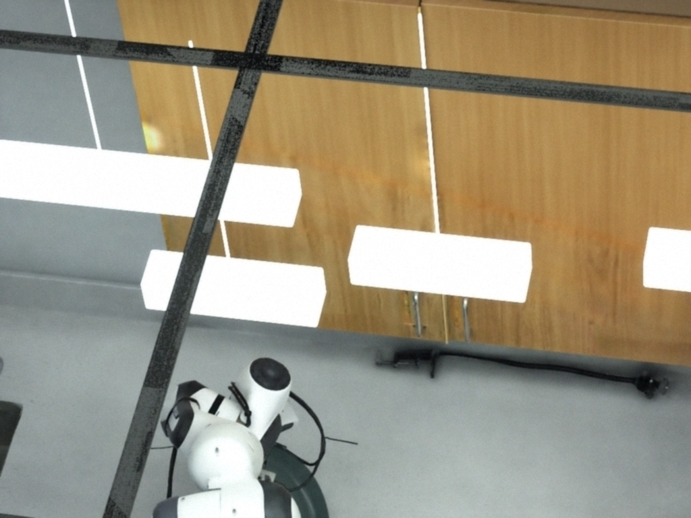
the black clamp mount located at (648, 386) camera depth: 4.85m
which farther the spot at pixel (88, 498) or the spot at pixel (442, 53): The spot at pixel (88, 498)
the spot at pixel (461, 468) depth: 4.81m
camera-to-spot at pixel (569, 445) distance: 4.82m
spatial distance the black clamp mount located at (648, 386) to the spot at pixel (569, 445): 0.18m
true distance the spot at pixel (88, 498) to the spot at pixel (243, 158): 0.97m
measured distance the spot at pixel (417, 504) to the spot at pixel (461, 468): 0.11m
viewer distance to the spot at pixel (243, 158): 4.11m
